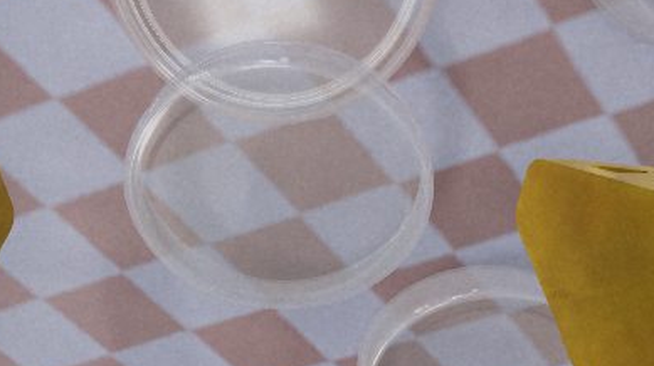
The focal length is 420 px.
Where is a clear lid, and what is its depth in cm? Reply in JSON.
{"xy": [231, 207], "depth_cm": 11.7}
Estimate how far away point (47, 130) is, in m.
0.131
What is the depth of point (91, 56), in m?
0.123
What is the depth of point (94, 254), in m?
0.145
